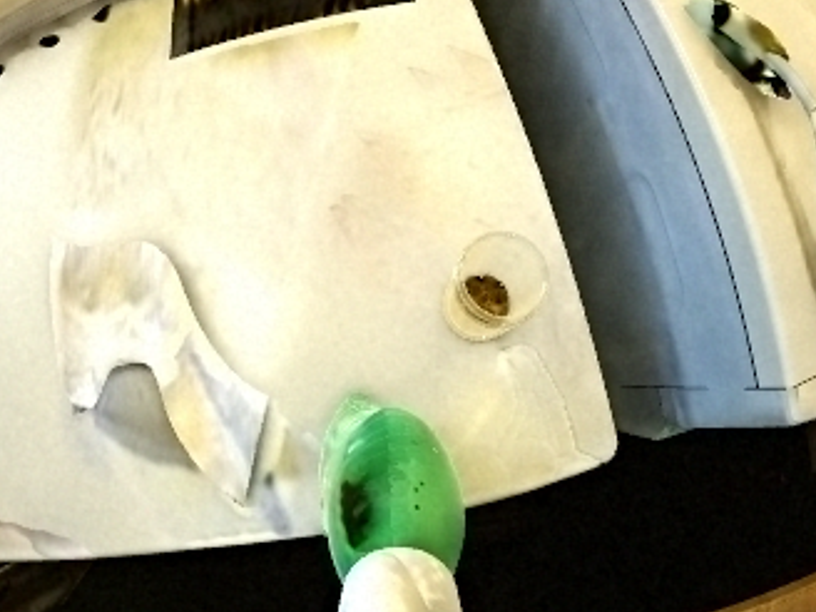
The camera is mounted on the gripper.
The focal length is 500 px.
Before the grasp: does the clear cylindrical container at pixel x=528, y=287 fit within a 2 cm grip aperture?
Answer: no
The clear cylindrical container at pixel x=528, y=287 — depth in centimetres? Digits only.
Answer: 27.5
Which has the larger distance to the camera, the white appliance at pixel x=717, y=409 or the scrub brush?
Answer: white appliance
